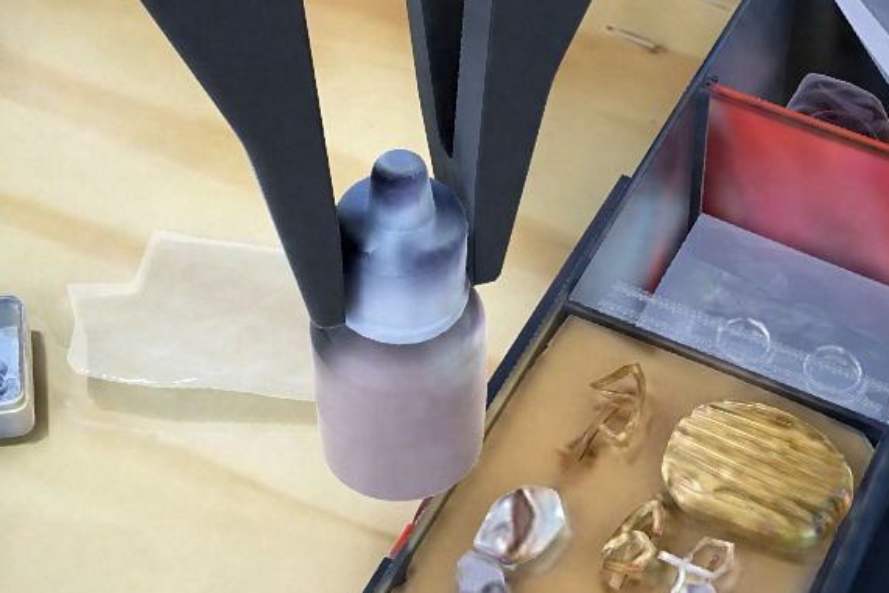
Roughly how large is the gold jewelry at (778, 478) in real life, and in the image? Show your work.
True size ≈ 2.7 cm
Edge pixels: (671, 439), (849, 505)
Apparent size = √((849 - 671)² + (505 - 439)²) = 190 px
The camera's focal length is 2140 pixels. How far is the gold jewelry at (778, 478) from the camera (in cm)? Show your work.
Depth = focal length · true size / apparent size = 2140 · 2.7 / 190 = 30.4 cm
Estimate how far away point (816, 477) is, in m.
0.304
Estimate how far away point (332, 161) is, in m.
0.413
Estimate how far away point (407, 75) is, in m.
0.428
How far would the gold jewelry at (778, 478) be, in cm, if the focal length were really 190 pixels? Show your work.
Depth = focal length · true size / apparent size = 190 · 2.7 / 190 = 2.7 cm
